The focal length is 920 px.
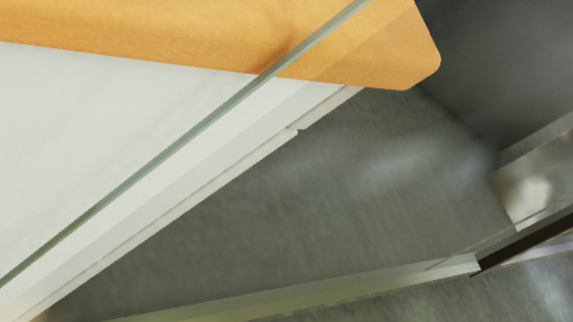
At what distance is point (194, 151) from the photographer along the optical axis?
570 millimetres

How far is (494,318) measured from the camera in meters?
1.497

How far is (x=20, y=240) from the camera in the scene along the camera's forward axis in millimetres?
607

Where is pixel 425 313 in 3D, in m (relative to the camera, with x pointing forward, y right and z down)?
(1.369, 0.198, 0.218)

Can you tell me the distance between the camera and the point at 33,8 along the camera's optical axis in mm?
337

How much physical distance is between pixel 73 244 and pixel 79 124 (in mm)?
200

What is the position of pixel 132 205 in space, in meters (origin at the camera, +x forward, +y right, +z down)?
(0.623, -0.105, 0.030)

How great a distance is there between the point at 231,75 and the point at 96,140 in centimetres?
8.4

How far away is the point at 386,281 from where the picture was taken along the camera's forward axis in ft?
4.246

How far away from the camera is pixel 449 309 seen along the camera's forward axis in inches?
55.82

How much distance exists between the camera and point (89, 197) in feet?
1.899

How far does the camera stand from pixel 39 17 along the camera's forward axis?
13.53 inches

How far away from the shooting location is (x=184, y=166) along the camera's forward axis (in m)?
0.590

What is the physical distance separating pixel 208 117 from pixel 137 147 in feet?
0.247

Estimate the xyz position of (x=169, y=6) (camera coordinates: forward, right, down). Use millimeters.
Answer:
(386, -50, -65)
